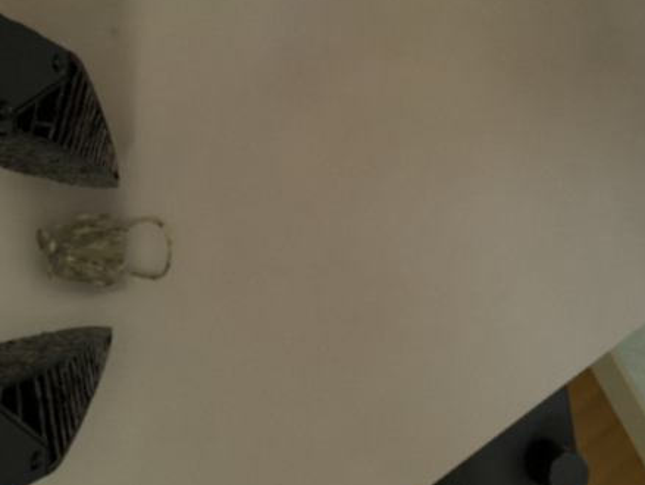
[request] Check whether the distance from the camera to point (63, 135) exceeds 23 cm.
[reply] no
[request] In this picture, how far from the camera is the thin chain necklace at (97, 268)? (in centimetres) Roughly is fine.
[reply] 20 cm
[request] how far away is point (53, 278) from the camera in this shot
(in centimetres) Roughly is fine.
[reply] 20 cm
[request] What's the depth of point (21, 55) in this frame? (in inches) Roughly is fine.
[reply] 5 in
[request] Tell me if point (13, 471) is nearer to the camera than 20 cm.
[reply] yes
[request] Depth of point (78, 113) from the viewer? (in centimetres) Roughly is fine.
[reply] 15 cm
